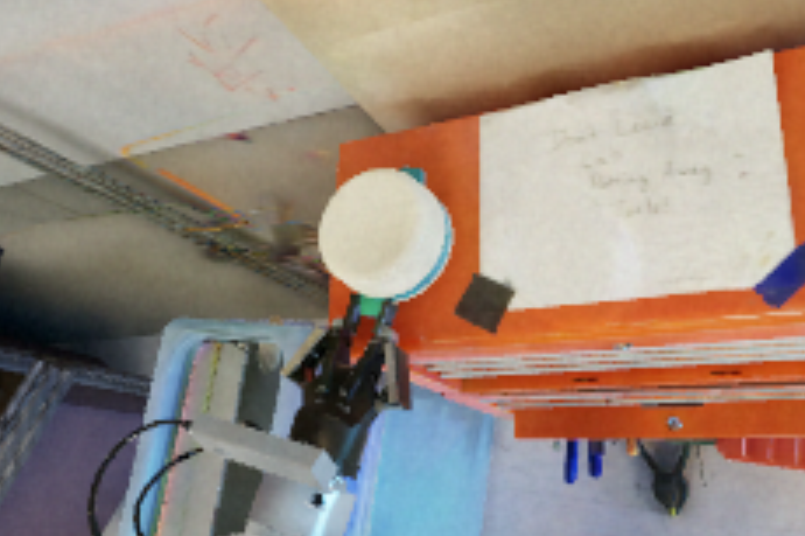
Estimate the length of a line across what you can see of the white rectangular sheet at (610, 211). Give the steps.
Real size ~ 28.0 cm
Endpoints: (480, 238), (787, 176)
Size in the image = sqrt((787 - 480)**2 + (238 - 176)**2) = 313 px
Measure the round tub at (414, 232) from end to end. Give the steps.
Real size ~ 13.1 cm
Endpoints: (352, 178), (419, 293)
Size in the image = sqrt((419 - 352)**2 + (293 - 178)**2) = 133 px
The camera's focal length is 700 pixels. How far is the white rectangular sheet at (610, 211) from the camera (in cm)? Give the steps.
Depth = focal length * real size / size in the image = 700 * 28.0 / 313 = 62.6 cm
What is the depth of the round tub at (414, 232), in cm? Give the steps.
Depth = focal length * real size / size in the image = 700 * 13.1 / 133 = 68.9 cm
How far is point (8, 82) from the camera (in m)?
0.851
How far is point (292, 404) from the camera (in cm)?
90.1
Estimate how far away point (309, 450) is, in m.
0.561
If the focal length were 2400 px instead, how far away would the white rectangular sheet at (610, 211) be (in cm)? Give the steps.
Depth = focal length * real size / size in the image = 2400 * 28.0 / 313 = 214.7 cm
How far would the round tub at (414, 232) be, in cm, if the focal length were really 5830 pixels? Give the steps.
Depth = focal length * real size / size in the image = 5830 * 13.1 / 133 = 574.2 cm
